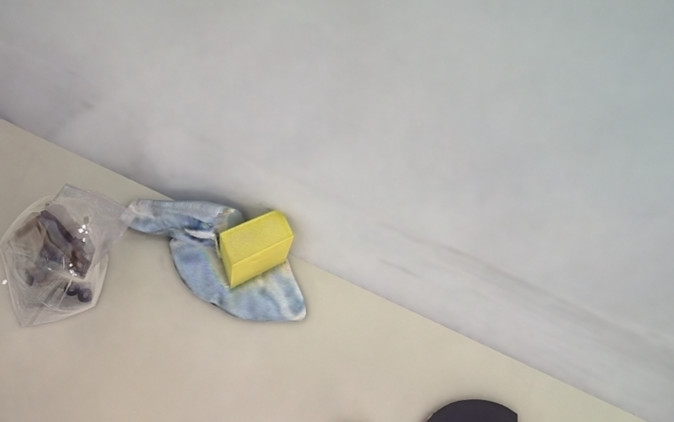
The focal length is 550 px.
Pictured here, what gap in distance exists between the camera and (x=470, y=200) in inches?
25.63

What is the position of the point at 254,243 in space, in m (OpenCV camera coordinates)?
(-0.119, 0.047, 0.793)

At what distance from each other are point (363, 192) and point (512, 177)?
201 mm

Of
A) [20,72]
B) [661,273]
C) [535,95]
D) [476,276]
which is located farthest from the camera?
[20,72]

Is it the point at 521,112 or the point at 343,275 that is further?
the point at 343,275

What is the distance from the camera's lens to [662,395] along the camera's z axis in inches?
31.56

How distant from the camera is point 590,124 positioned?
0.510 metres

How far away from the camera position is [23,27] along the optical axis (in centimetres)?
73.8

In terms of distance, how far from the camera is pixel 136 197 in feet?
3.016

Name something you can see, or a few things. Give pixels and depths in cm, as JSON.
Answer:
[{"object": "yellow block", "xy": [271, 236], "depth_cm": 80.5}, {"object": "clear plastic bag", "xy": [52, 287], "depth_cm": 70.4}, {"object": "light blue cloth", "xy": [200, 223], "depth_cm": 82.6}]

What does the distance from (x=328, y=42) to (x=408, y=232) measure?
29.5 cm

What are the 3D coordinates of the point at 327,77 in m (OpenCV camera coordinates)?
(-0.010, -0.146, 0.595)

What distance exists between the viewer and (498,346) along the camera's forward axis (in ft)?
2.878

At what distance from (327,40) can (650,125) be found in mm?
317

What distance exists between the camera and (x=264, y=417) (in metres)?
0.767

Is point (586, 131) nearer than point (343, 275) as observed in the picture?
Yes

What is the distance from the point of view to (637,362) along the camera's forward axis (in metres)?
0.764

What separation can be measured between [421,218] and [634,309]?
290mm
